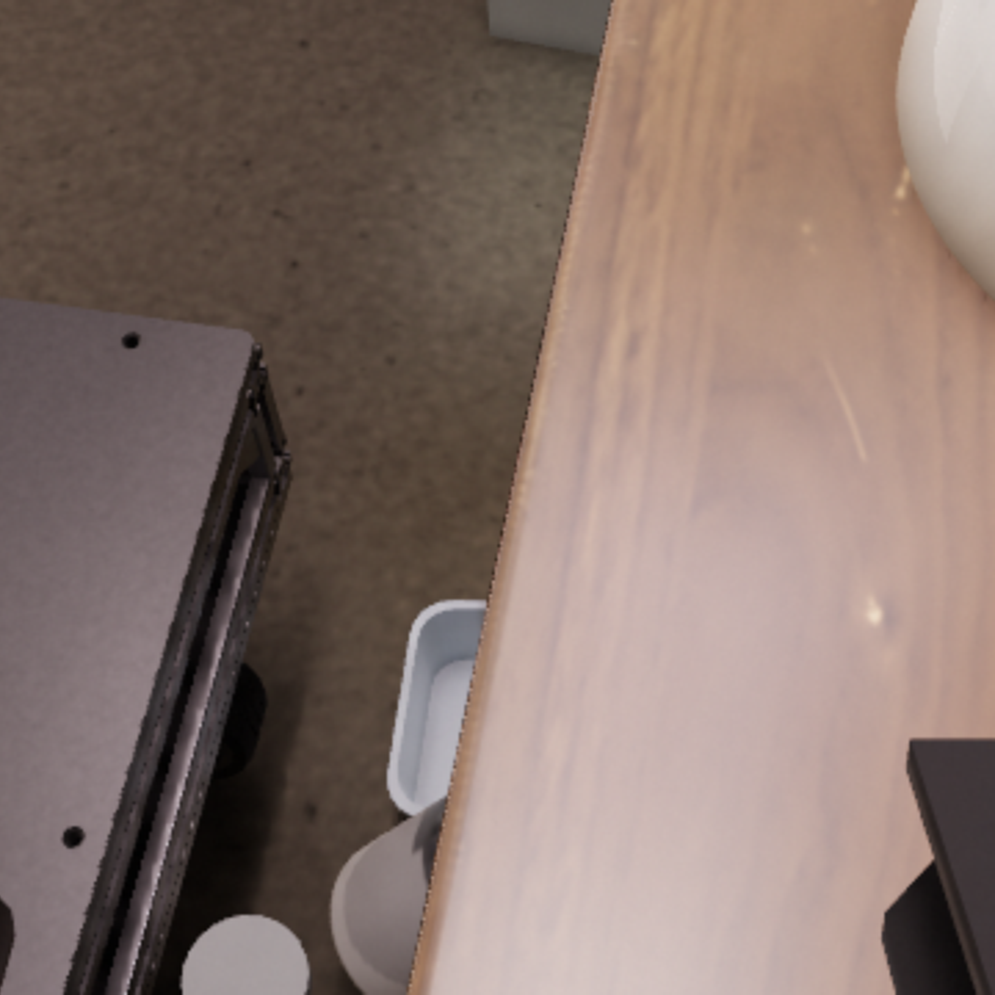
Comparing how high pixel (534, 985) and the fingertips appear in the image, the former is lower.
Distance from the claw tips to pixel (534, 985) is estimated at 145 millimeters.
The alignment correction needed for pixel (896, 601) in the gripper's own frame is 75 millimeters right and 78 millimeters down.
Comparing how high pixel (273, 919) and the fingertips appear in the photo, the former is lower.
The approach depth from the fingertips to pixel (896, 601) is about 142 millimeters.
